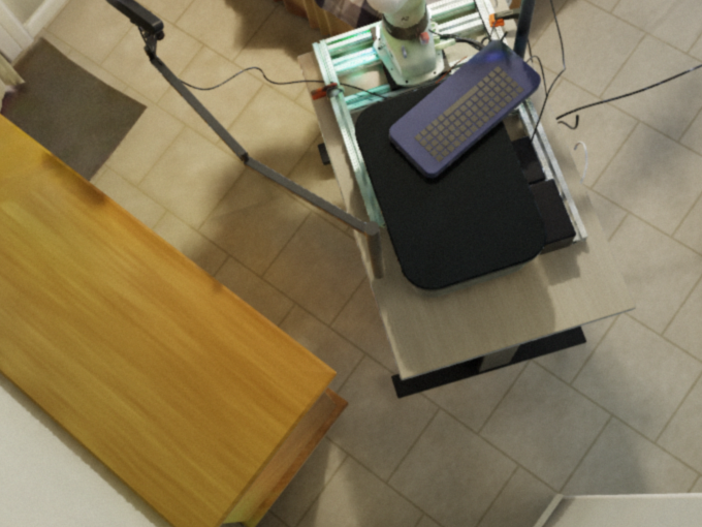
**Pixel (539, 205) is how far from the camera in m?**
2.19

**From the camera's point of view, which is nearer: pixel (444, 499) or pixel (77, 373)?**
pixel (77, 373)

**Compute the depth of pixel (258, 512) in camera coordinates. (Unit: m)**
2.76

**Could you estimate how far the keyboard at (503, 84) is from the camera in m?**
2.16

